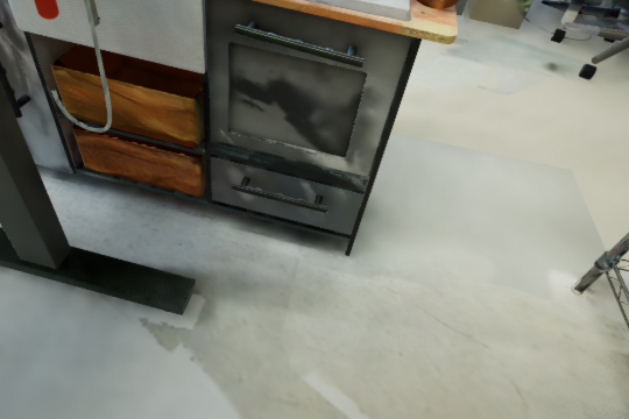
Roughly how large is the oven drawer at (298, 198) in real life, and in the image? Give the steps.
Real span ~ 32.6 cm
Edge pixels: (210, 176), (357, 213)
Span in the image = sqrt((357 - 210)**2 + (213 - 176)**2) = 152 px
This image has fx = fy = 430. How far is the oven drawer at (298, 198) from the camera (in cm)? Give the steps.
Distance from the camera = focal length * real span / span in the image = 430 * 32.6 / 152 = 92.2 cm
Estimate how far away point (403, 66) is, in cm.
70.8
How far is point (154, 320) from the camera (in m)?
0.84
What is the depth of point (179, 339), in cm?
82.3
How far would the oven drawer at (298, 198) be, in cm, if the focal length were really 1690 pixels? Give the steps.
Distance from the camera = focal length * real span / span in the image = 1690 * 32.6 / 152 = 362.5 cm
